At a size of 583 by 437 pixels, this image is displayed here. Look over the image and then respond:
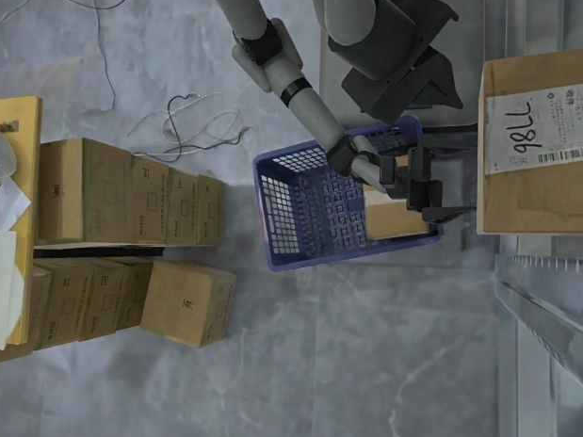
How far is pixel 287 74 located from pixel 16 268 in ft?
2.363

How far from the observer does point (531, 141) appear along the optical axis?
457 mm

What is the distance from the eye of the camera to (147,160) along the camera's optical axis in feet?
4.211

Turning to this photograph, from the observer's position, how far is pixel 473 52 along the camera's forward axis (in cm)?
124.8

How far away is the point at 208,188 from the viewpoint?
1.601 meters

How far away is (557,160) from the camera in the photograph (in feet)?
1.472

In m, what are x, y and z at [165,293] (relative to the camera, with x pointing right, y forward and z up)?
(-0.419, 1.554, -0.248)

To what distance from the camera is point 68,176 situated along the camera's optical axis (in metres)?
1.069

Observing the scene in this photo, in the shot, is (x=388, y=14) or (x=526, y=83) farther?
(x=526, y=83)

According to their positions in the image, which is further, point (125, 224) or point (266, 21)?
point (125, 224)

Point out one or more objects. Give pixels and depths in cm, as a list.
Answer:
- blue plastic crate (283, 261): 140.0 cm

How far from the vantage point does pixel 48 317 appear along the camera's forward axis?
1331 millimetres

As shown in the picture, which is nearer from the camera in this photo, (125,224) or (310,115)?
(310,115)

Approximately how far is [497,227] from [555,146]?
9.6cm

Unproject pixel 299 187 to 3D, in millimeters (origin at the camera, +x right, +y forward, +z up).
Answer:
(26, 1581, 105)

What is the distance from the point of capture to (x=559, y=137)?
45.0 cm

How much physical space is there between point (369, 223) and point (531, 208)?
901 millimetres

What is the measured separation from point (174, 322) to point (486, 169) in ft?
4.191
